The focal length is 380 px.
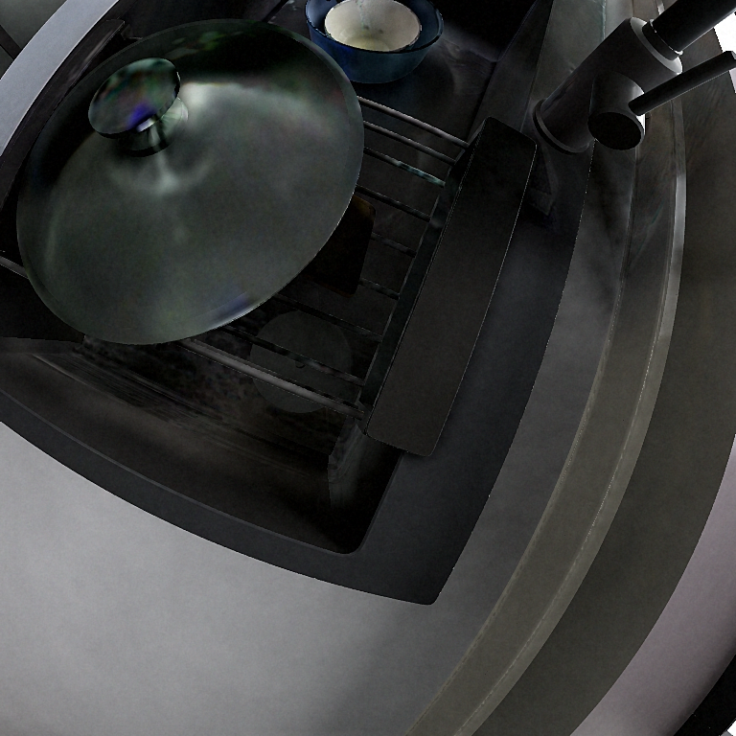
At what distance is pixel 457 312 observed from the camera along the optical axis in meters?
0.21

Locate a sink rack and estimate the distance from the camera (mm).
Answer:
(439, 322), 209 mm

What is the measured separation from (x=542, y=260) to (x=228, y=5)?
48.1 centimetres

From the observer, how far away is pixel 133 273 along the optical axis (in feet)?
0.55

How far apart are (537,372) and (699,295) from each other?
125 mm

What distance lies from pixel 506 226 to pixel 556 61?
19.6 centimetres

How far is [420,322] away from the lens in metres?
0.21

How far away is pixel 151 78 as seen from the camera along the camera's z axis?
0.404 ft

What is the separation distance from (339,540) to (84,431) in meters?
0.19

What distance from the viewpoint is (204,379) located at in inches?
15.17

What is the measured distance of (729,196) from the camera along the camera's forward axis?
0.15 metres

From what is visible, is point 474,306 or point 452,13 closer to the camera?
point 474,306

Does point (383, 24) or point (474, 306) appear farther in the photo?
point (383, 24)

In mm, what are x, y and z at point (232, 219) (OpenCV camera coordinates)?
(-69, -75, 174)

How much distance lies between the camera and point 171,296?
17.7 centimetres

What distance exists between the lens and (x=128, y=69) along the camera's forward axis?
12.1cm

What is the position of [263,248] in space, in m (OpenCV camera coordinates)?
(-0.054, -0.062, 0.184)

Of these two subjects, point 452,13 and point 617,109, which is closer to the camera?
point 617,109
